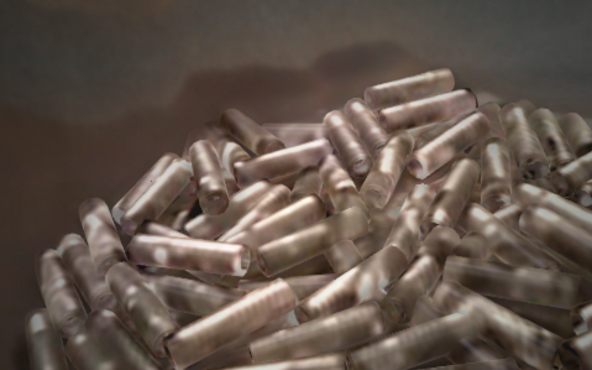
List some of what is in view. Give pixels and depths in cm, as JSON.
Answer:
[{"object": "metal casing", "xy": [182, 350], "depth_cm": 16.2}]

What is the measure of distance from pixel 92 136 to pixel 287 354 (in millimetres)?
115

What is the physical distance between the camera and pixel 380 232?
0.21 meters

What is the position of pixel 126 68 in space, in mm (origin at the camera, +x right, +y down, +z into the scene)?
(-59, -41, 260)

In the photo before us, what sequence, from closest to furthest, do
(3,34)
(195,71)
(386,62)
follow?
(3,34)
(195,71)
(386,62)

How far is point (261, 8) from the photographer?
28.9 centimetres

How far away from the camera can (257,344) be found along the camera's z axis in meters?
0.17

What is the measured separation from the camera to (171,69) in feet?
0.89

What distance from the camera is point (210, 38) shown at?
0.28 metres

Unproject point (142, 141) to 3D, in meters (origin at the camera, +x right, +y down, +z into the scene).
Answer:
(-0.053, -0.015, 0.254)

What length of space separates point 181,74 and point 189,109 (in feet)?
0.04

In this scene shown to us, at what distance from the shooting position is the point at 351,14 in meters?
0.30

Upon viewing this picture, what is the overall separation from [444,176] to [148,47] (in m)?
0.12

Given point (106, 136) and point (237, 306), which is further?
point (106, 136)

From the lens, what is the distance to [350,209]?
204 mm

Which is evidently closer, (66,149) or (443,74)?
(66,149)

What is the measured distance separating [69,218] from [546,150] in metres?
0.15

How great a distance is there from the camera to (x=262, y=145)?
24.1cm
